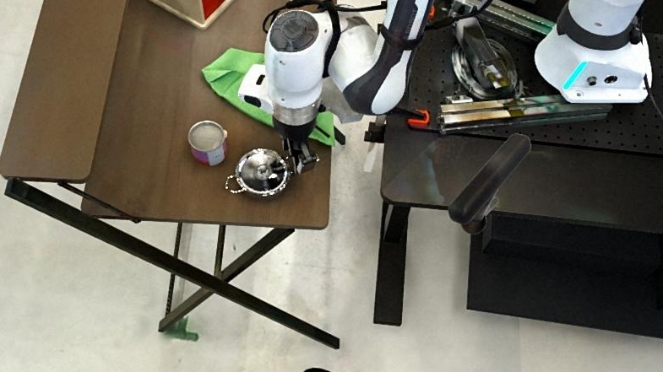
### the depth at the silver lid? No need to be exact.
4 feet.

